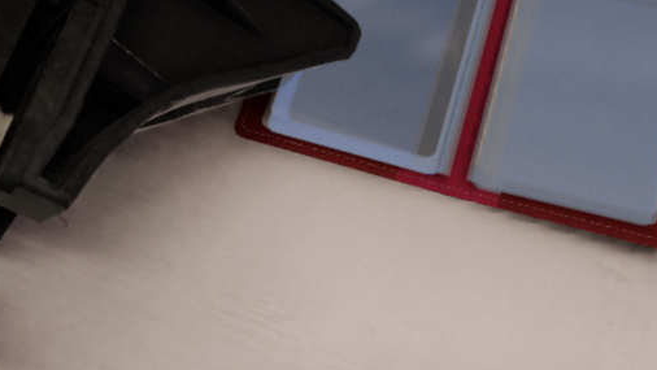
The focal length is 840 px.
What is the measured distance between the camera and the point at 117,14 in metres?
0.196

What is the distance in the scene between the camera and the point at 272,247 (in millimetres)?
285

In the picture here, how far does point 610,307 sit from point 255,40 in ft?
0.480

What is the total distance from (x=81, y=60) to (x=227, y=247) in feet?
0.356

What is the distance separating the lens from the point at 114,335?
0.272 metres

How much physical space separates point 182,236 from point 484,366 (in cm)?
11.0

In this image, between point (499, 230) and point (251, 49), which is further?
point (499, 230)

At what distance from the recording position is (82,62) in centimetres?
19.1

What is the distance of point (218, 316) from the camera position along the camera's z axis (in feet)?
0.903

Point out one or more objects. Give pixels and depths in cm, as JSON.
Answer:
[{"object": "card holder", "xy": [545, 139], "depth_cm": 29.2}]

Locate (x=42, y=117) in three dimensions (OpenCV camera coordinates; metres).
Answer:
(-0.062, -0.015, 0.182)

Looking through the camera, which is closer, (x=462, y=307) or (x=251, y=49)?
(x=251, y=49)

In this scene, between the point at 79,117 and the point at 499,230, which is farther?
the point at 499,230

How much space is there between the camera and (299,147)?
0.296 metres

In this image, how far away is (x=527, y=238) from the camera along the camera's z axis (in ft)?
0.942

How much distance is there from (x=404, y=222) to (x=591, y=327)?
7.1 cm

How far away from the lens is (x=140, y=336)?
0.893 ft

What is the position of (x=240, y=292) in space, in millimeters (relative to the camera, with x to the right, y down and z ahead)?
(-29, 36, 278)
